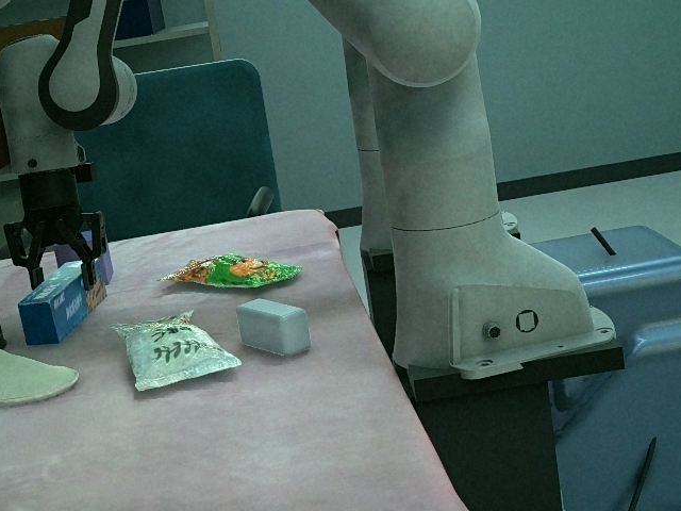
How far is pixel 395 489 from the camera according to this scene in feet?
3.264

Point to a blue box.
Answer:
(64,308)

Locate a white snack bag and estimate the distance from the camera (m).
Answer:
[179,348], 1.345 m

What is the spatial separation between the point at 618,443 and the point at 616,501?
73 mm

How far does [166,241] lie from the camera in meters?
2.049

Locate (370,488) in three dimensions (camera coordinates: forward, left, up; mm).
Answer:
(1004, -25, -191)

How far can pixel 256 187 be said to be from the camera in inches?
105.54

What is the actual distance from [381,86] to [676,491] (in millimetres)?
607

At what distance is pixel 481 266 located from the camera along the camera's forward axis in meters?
1.181

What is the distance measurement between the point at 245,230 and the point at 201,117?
0.679 meters

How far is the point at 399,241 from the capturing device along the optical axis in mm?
1202

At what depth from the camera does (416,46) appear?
1.058 m

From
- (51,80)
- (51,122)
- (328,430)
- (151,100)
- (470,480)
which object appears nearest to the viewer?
(328,430)

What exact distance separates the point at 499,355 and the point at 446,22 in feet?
1.093

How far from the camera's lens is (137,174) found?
2688 mm

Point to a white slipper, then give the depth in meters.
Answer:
(12, 384), 1.357 meters

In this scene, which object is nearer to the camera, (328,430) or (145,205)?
(328,430)

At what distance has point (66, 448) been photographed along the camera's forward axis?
1.192 metres

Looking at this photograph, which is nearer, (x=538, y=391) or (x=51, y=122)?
(x=538, y=391)

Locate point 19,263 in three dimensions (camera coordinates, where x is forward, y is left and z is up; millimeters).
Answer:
(1666, 438, -11)
